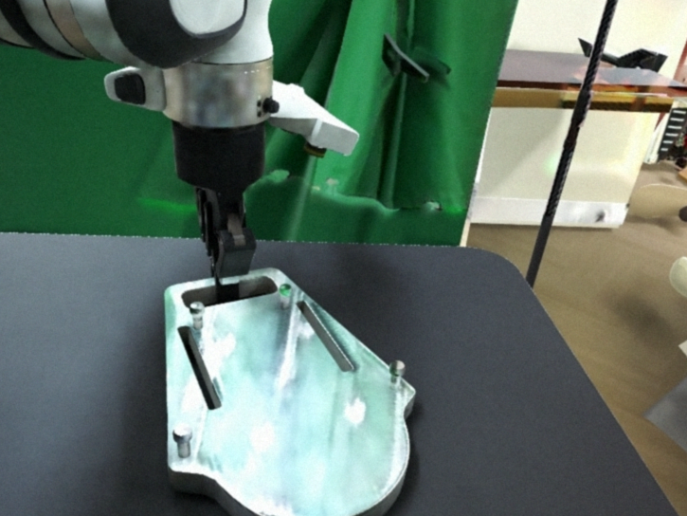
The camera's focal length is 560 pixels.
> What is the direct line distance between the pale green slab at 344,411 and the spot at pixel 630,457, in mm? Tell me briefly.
Just about 222mm.
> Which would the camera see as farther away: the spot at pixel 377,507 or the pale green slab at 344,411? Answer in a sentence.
That's the pale green slab at 344,411.
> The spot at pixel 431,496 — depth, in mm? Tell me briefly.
Somewhere near 383mm.
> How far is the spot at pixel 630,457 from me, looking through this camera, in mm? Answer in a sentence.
Its depth is about 426mm.
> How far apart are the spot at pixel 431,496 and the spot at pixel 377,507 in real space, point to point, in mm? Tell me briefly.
Straight line: 49mm.
